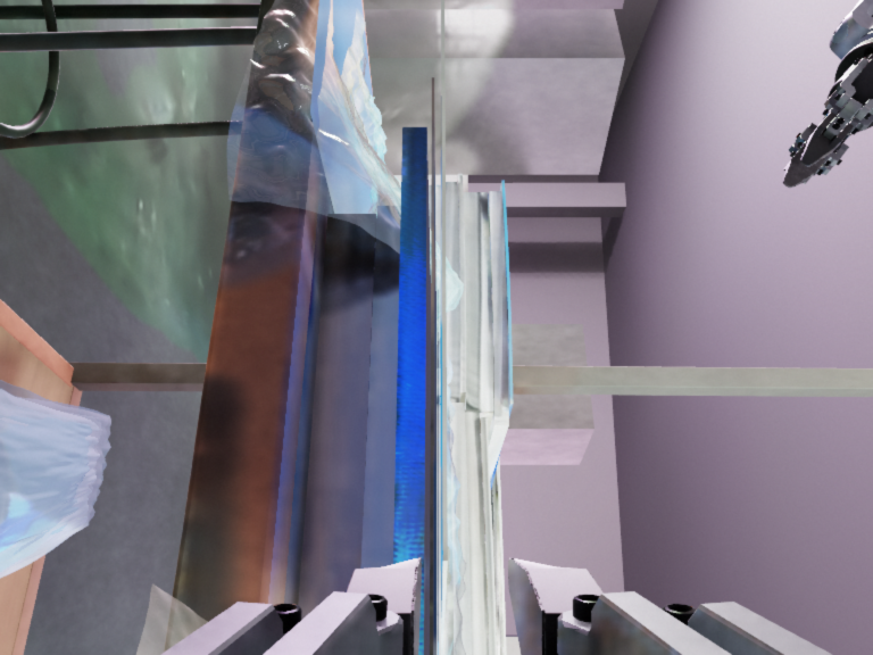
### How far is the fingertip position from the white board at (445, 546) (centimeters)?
1.1cm.

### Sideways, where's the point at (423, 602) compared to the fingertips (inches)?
Left: 0.4in.

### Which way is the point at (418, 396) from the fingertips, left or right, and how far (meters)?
Left: 0.013m.

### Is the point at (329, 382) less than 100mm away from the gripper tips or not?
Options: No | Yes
No

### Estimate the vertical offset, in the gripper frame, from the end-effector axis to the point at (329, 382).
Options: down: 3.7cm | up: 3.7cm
up: 3.7cm

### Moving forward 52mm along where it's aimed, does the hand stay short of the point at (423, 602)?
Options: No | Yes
Yes

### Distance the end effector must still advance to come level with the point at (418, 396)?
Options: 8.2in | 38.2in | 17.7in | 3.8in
3.8in

